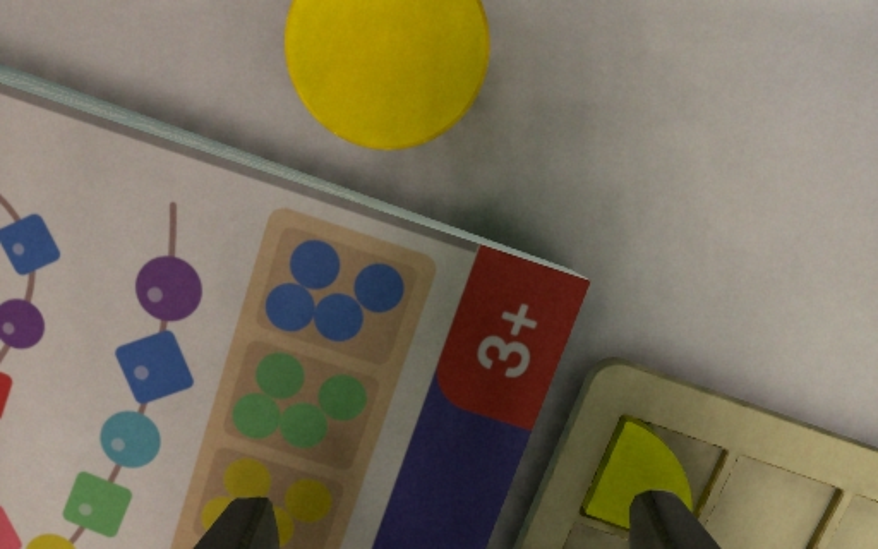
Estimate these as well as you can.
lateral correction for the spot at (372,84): left
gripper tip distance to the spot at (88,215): 9 centimetres
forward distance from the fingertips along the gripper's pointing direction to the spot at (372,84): 4 centimetres
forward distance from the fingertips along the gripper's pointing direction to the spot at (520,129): 9 centimetres
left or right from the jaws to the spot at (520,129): right
